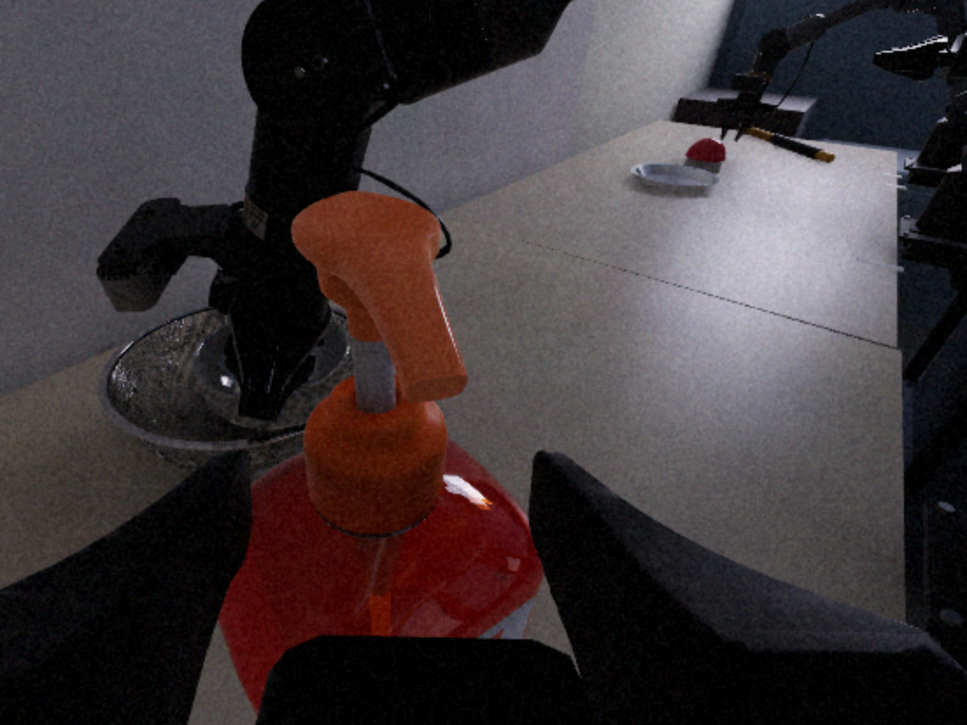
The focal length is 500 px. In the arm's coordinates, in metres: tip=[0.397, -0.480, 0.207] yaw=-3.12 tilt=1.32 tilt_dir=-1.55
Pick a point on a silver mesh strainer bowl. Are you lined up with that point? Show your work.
Silver mesh strainer bowl: at (158, 449)
Where the gripper would land if lowered vertically: (396, 714)
Offset right in the image ≈ -0.165 m
Offset up in the image ≈ 0.171 m
Image right, in the arm's axes = (cos(yaw), sin(yaw)) = (cos(-3.12), sin(-3.12)) = (-1.000, -0.022)
Image up, in the arm's axes = (-sin(yaw), cos(yaw)) = (0.022, -1.000)
Move = offset right · image right + offset up · image up = -0.165 · (-1.000, -0.022) + 0.171 · (0.022, -1.000) = (0.169, -0.167) m
Goal = tip + move = (0.397, -0.480) + (0.169, -0.167) = (0.566, -0.647) m
Length of the move = √(0.169² + (-0.167)²) = 0.238 m
Lined up (within 0.02 m)? 0.238 ≥ 0.02, so no
